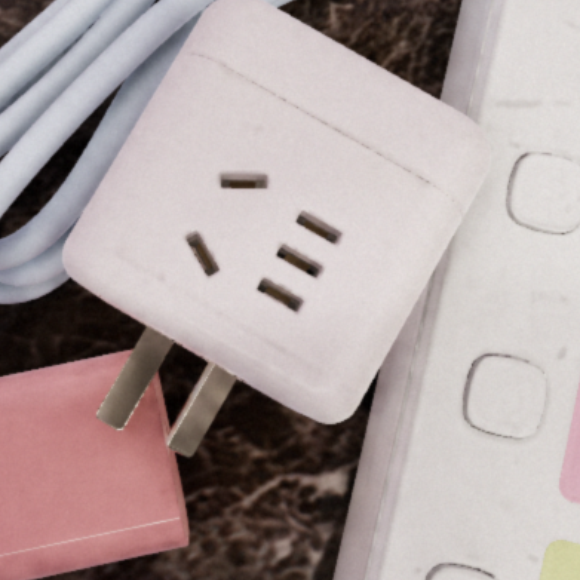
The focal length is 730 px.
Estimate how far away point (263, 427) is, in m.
0.174
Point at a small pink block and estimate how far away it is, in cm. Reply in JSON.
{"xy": [109, 494], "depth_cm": 14.5}
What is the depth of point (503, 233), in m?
0.147
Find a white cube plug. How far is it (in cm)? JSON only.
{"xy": [347, 200], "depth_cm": 11.9}
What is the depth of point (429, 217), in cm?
11.9
